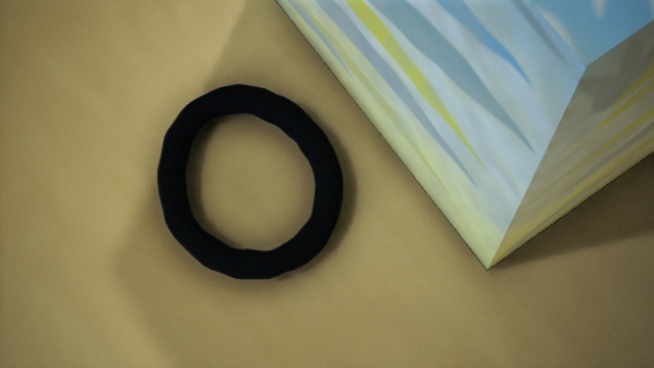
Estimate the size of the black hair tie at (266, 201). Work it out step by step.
True size ≈ 5.4 cm
Endpoints: (178, 114), (318, 253)
Size in the image = √((318 − 178)² + (253 − 114)²) = 197 px
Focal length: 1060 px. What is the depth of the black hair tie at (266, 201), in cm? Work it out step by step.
Distance = focal length × true size / size in the image = 1060 × 5.4 / 197 = 29.1 cm
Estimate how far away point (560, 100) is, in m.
0.17
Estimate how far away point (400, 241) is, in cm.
28.3
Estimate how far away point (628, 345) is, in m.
0.27
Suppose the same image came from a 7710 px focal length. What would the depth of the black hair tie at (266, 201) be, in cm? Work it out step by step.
Distance = focal length × true size / size in the image = 7710 × 5.4 / 197 = 211.3 cm
